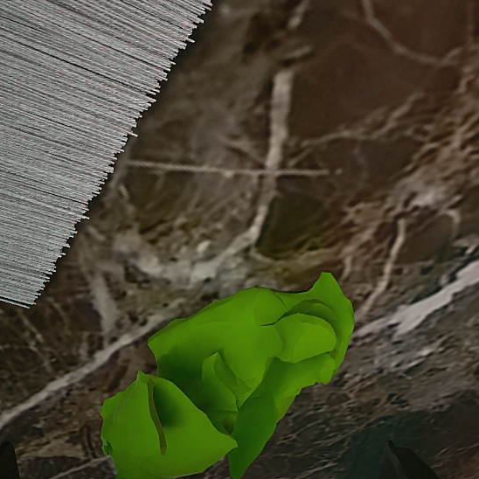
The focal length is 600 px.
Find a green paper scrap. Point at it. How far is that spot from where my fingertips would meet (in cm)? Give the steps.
Where the fingertips would meet: pixel (207, 475), depth ≈ 13.1 cm
Green paper scrap: pixel (176, 412), depth ≈ 11.6 cm
Forward = object depth - fingertip depth = 11.6 - 13.1 = -1.5 cm
Right of the fingertips ≈ -0.5 cm
Down from the fingertips ≈ -1.8 cm
Distance = √(forward² + right² + down²) = √((-1.5)² + (-0.5)² + (-1.8)²) = 2.4 cm
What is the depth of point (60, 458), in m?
0.191
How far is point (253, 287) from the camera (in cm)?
14.2
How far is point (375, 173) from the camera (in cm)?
12.1
